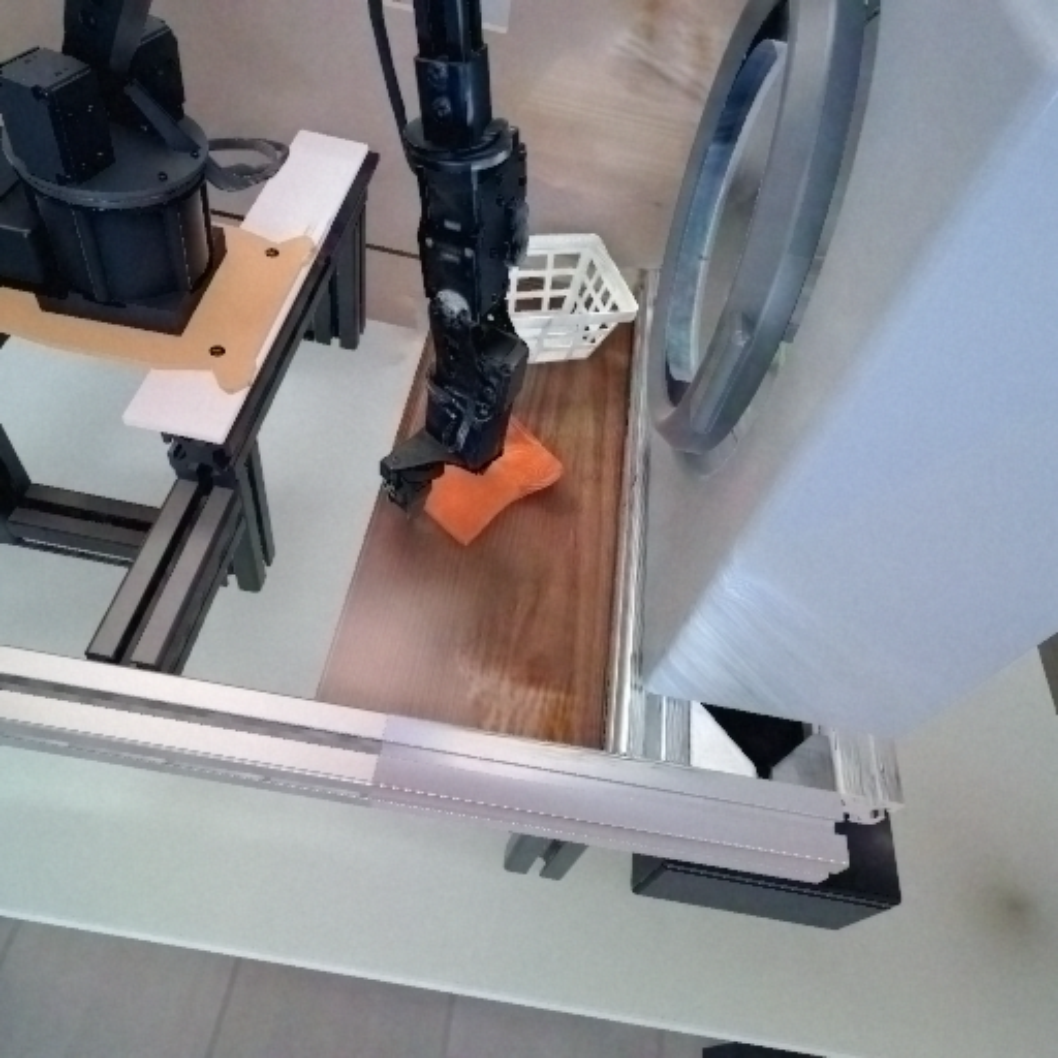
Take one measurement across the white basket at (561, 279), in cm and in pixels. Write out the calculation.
Actual size: about 10.4 cm
Opposite edges: (544, 235), (590, 354)
Size in the image = sqrt((590 - 544)^2 + (354 - 235)^2) = 128 px
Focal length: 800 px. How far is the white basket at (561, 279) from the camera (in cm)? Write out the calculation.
Distance = focal length * actual size / size in the image = 800 * 10.4 / 128 = 65.0 cm
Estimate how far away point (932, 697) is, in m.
0.416
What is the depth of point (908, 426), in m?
0.271
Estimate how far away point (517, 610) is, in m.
0.516
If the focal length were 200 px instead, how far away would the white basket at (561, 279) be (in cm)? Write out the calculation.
Distance = focal length * actual size / size in the image = 200 * 10.4 / 128 = 16.2 cm
